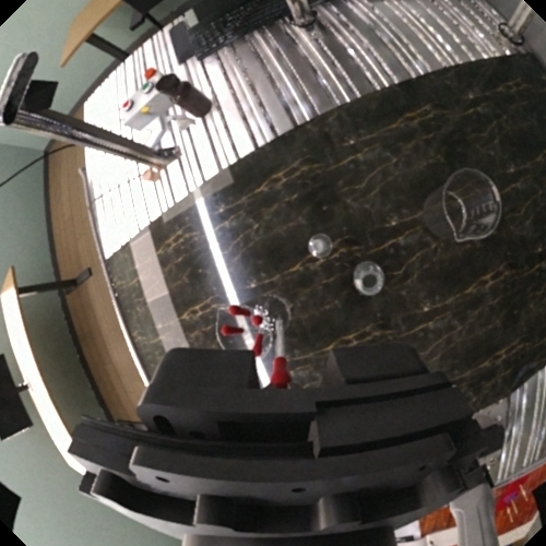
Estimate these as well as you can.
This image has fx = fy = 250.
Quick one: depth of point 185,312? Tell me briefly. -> Along the camera's viewing axis, point 185,312 is 50.1 centimetres out.
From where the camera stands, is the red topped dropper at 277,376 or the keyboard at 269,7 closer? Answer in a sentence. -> For the red topped dropper at 277,376 versus the keyboard at 269,7, closer to the camera is the red topped dropper.
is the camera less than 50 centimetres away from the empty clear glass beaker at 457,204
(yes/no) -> Yes
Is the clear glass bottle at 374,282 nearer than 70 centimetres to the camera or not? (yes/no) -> Yes
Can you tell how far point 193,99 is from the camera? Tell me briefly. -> The photo places point 193,99 at a depth of 37.9 centimetres.
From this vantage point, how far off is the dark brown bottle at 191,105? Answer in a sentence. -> In camera coordinates, the dark brown bottle at 191,105 has a depth of 38.8 centimetres.
